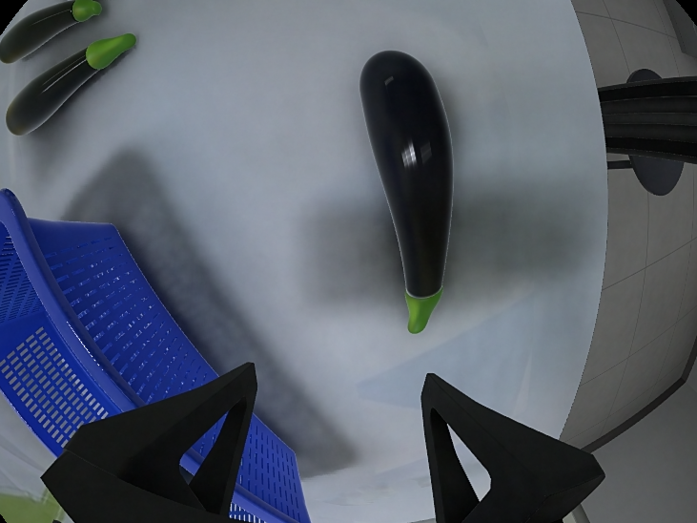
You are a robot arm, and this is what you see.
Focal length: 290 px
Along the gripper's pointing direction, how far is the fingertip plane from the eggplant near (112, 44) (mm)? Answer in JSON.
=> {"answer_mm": 74}
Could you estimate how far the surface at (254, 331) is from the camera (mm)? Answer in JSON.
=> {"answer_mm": 214}
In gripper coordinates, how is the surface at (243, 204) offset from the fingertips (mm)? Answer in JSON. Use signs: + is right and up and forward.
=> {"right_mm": -66, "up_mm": 60, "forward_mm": 93}
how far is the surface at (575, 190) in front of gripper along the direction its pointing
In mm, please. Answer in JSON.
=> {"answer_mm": 94}
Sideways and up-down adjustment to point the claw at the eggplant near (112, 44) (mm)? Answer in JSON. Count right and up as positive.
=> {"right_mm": -169, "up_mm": 197}
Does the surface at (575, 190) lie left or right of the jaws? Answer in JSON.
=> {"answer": "right"}
